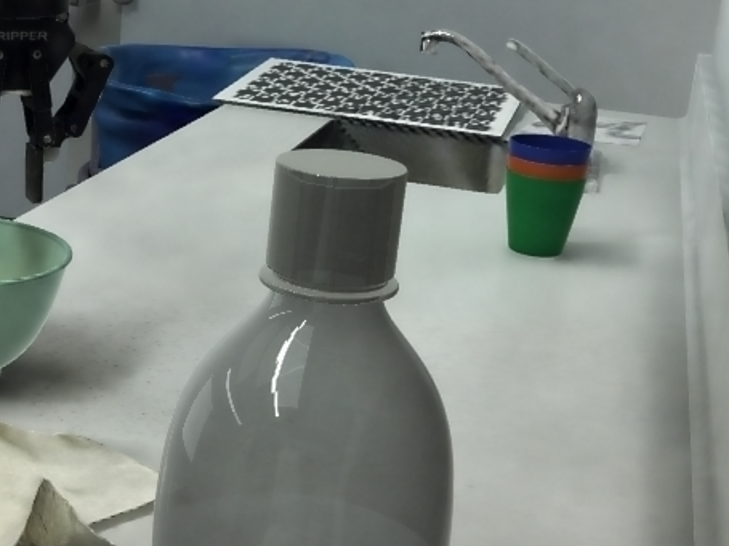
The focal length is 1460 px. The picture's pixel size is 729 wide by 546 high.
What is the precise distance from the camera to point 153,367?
1.02m

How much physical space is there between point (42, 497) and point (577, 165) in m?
0.78

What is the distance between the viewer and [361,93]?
6.955 ft

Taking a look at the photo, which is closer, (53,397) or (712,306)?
(53,397)

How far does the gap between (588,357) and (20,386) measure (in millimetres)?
440

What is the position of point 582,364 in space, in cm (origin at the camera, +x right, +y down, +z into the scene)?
(16.3, 6.9, 112.7)

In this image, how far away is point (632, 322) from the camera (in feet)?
4.08

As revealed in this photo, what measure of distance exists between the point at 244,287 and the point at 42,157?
1.014 ft

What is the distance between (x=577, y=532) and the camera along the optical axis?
846 mm

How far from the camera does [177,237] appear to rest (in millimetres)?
1344

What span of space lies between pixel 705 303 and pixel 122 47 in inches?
62.37

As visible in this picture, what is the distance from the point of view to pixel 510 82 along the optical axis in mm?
1792

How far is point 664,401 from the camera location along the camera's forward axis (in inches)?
42.11

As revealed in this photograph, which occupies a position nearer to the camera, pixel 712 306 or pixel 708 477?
pixel 708 477

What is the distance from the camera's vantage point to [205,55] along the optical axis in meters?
2.73

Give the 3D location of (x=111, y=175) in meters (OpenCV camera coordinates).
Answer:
(-0.271, -0.105, 1.553)
